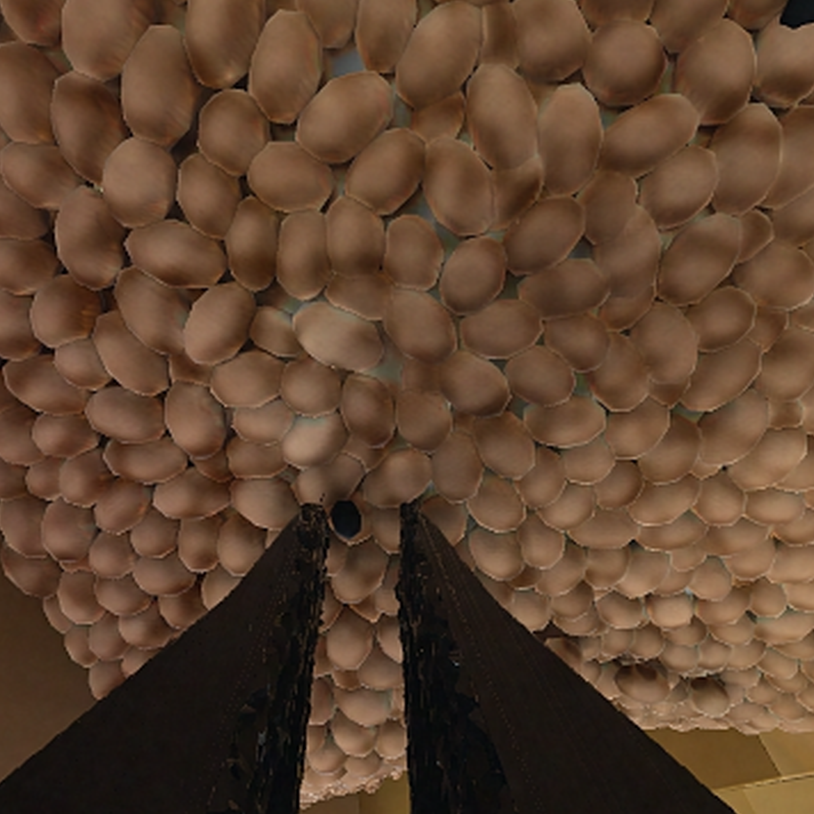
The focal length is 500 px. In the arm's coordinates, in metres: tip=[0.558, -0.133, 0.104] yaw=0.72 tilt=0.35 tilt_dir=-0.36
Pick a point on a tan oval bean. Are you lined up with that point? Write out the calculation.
Tan oval bean: at (650, 689)
Where the gripper would land: (355, 488)
Offset right in the picture ≈ 0.084 m
Offset up in the picture ≈ -0.072 m
Picture right, in the arm's axes = (cos(yaw), sin(yaw)) = (cos(0.72), sin(0.72)) = (0.752, 0.659)
Picture up, in the arm's axes = (-sin(yaw), cos(yaw)) = (-0.659, 0.752)
Move = offset right × picture right + offset up × picture up = 0.084 × (0.752, 0.659) + (-0.072) × (-0.659, 0.752) = (0.111, 0.001) m
New position = tip + move = (0.558, -0.133) + (0.111, 0.001) = (0.669, -0.132) m
Length of the move = √(0.111² + 0.001²) = 0.111 m
Lined up (within 0.02 m)? 0.111 ≥ 0.02, so no
